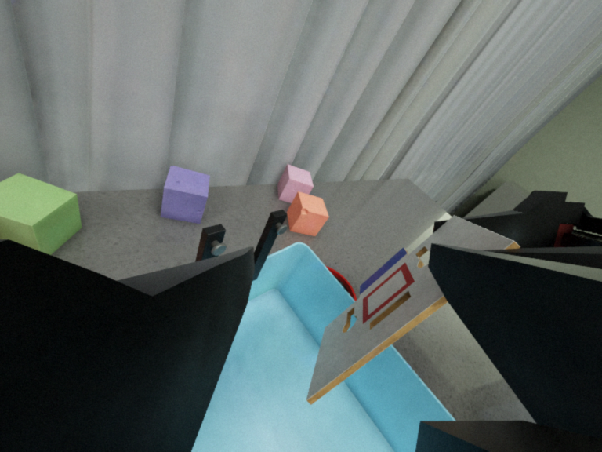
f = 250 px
- d(the purple block at pixel (189, 184), the pink block at pixel (300, 179)): 24.5 centimeters
- d(the board at pixel (391, 285), the bracket at pixel (259, 259)): 14.8 centimeters
- d(the orange block at pixel (312, 209), the surface at (518, 93)): 129.9 centimeters
- d(the surface at (289, 179), the surface at (363, 126)): 28.3 centimeters
- d(the surface at (367, 359), the surface at (391, 246)): 56.3 centimeters
- d(the surface at (309, 121), the surface at (208, 169)): 23.0 centimeters
- the purple block at pixel (189, 184) distance from lens: 39.2 centimeters
